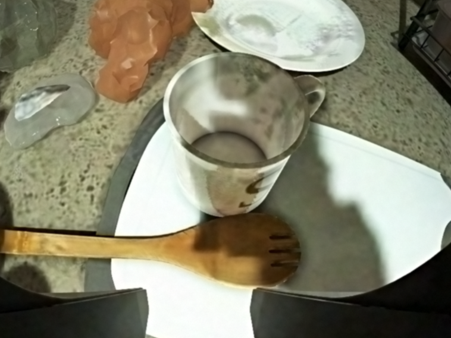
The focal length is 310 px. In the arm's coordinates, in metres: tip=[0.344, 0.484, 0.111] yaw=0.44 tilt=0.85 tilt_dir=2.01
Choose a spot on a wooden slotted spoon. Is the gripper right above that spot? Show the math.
Wooden slotted spoon: pixel (238, 253)
Spot straight below the gripper: (197, 304)
Gap right in the image ≈ 0.033 m
Gap up in the image ≈ 0.041 m
Image right, in the arm's axes = (cos(yaw), sin(yaw)) = (cos(0.44), sin(0.44)) = (0.905, 0.426)
Image up, in the arm's axes = (-sin(yaw), cos(yaw)) = (-0.426, 0.905)
Move = gap right × image right + gap up × image up = 0.033 × (0.905, 0.426) + 0.041 × (-0.426, 0.905) = (0.012, 0.051) m
Goal = tip + move = (0.344, 0.484) + (0.012, 0.051) = (0.356, 0.535) m
Length of the move = √(0.012² + 0.051²) = 0.052 m
Lined up (within 0.02 m)? 0.052 ≥ 0.02, so no
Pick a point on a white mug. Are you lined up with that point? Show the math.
White mug: pixel (225, 158)
Spot straight below the gripper: (197, 304)
Gap right in the image ≈ 0.025 m
Gap up in the image ≈ 0.128 m
Image right, in the arm's axes = (cos(yaw), sin(yaw)) = (cos(0.44), sin(0.44)) = (0.905, 0.426)
Image up, in the arm's axes = (-sin(yaw), cos(yaw)) = (-0.426, 0.905)
Move = gap right × image right + gap up × image up = 0.025 × (0.905, 0.426) + 0.128 × (-0.426, 0.905) = (-0.032, 0.126) m
Goal = tip + move = (0.344, 0.484) + (-0.032, 0.126) = (0.312, 0.610) m
Length of the move = √((-0.032)² + 0.126²) = 0.130 m
Lined up (within 0.02 m)? 0.130 ≥ 0.02, so no
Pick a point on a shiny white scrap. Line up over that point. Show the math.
Shiny white scrap: pixel (34, 100)
Spot straight below the gripper: (197, 304)
Gap right in the image ≈ -0.177 m
Gap up in the image ≈ 0.197 m
Image right, in the arm's axes = (cos(yaw), sin(yaw)) = (cos(0.44), sin(0.44)) = (0.905, 0.426)
Image up, in the arm's axes = (-sin(yaw), cos(yaw)) = (-0.426, 0.905)
Move = gap right × image right + gap up × image up = -0.177 × (0.905, 0.426) + 0.197 × (-0.426, 0.905) = (-0.244, 0.103) m
Goal = tip + move = (0.344, 0.484) + (-0.244, 0.103) = (0.100, 0.587) m
Length of the move = √((-0.244)² + 0.103²) = 0.265 m
Already lined up (within 0.02 m)? 0.265 ≥ 0.02, so no
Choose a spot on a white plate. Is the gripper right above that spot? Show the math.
White plate: pixel (297, 35)
Spot straight below the gripper: (197, 304)
Gap right in the image ≈ 0.131 m
Gap up in the image ≈ 0.323 m
Image right, in the arm's axes = (cos(yaw), sin(yaw)) = (cos(0.44), sin(0.44)) = (0.905, 0.426)
Image up, in the arm's axes = (-sin(yaw), cos(yaw)) = (-0.426, 0.905)
Move = gap right × image right + gap up × image up = 0.131 × (0.905, 0.426) + 0.323 × (-0.426, 0.905) = (-0.019, 0.348) m
Goal = tip + move = (0.344, 0.484) + (-0.019, 0.348) = (0.325, 0.832) m
Length of the move = √((-0.019)² + 0.348²) = 0.349 m
Lined up (within 0.02 m)? 0.349 ≥ 0.02, so no
